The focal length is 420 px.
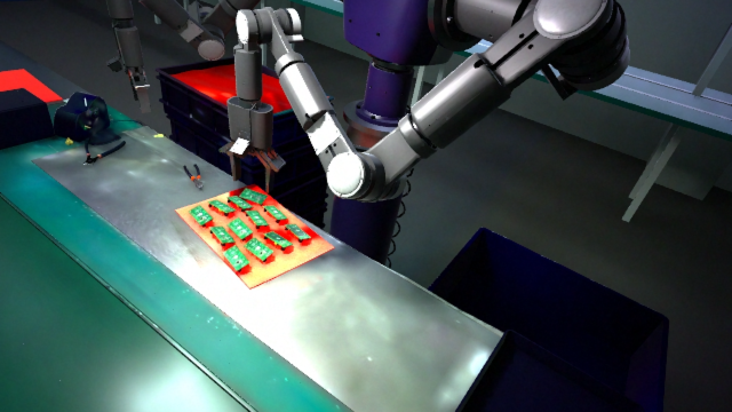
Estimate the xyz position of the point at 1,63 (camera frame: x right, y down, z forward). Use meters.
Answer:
(-1.166, -0.456, 1.345)

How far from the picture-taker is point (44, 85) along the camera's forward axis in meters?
1.258

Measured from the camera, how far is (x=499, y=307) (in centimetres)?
106.0

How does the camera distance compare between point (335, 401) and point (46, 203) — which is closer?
point (335, 401)

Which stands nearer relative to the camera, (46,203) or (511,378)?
(511,378)

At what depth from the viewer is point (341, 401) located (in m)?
0.597

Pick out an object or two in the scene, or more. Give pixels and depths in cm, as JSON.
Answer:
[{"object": "green circuit board", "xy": [238, 224], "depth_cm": 85.0}, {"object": "plastic bin", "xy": [197, 110], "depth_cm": 123.3}]

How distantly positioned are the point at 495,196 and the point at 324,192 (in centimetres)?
148.4

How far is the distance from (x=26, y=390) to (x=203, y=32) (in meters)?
0.894

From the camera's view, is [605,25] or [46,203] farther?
[46,203]

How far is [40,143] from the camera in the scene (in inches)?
39.81

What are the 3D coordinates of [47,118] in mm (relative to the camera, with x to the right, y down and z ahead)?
(-767, -211, 1012)

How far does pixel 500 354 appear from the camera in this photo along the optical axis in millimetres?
703

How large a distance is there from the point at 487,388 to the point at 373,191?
35.1 cm

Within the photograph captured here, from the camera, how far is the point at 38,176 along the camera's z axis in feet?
2.973

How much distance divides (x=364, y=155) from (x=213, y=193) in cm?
44.7

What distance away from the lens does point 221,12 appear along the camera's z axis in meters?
1.136

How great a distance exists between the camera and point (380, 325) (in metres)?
0.718
